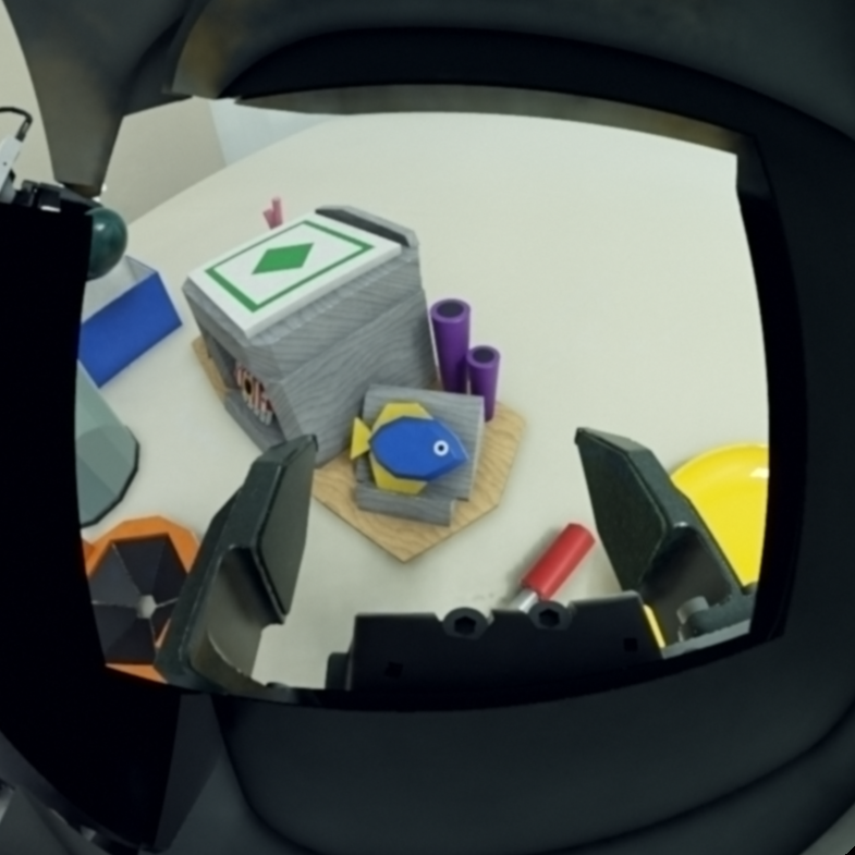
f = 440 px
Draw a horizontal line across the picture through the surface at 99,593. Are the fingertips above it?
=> Yes
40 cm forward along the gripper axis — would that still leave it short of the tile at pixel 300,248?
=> No
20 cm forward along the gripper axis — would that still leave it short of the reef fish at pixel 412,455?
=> No
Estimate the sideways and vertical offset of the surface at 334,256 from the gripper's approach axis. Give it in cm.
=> Left 5.5 cm, then up 2.1 cm
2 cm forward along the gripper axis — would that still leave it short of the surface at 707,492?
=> Yes
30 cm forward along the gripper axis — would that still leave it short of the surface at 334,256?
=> No
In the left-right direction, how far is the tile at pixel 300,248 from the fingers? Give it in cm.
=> Left 8.0 cm
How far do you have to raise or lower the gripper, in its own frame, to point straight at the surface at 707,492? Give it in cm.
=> Down 8.7 cm
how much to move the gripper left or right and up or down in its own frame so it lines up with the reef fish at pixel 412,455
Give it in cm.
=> Left 1.0 cm, then down 6.9 cm
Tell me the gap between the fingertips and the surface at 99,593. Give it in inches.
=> 9.2 in
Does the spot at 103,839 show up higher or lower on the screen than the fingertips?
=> Lower
